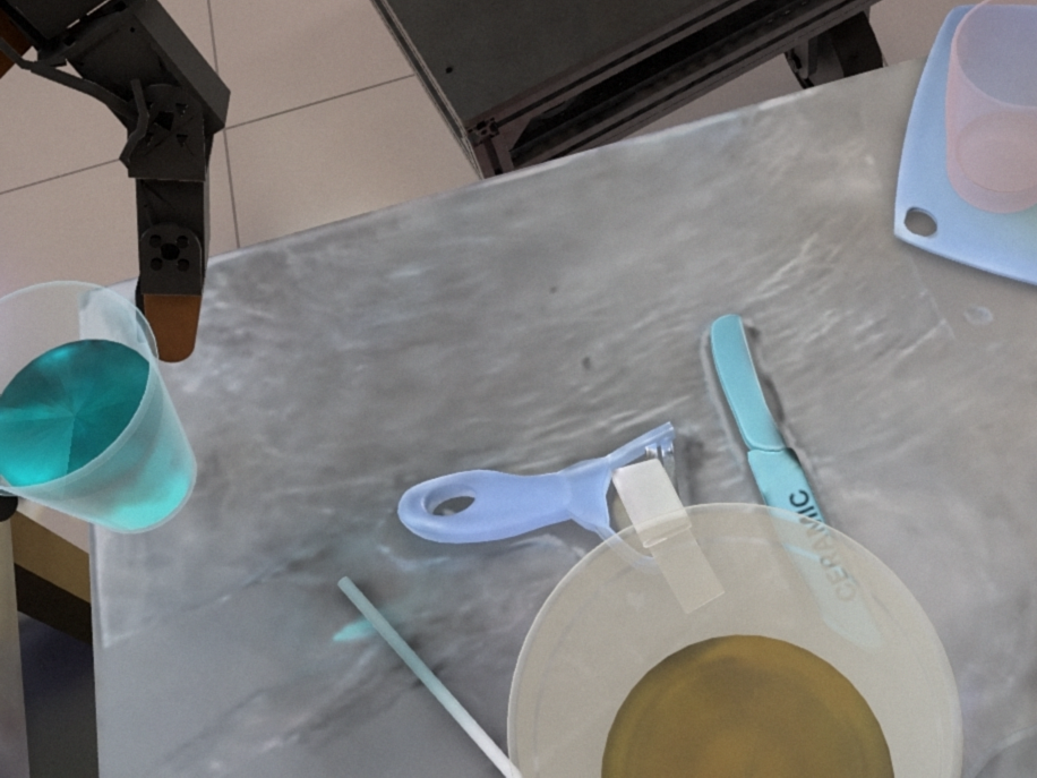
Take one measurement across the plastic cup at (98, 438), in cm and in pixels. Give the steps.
Actual span ≈ 8.4 cm
Opposite edges: (98, 285), (98, 525)
Span in pixels = 525 - 285 = 240 px
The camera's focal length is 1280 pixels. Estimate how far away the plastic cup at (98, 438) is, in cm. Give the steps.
Distance = focal length × actual span / span in pixels = 1280 × 8.4 / 240 = 44.8 cm
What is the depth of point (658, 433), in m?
0.556
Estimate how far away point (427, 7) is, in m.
1.165
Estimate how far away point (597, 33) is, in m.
1.121
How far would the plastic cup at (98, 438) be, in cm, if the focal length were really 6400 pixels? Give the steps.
Distance = focal length × actual span / span in pixels = 6400 × 8.4 / 240 = 224.0 cm
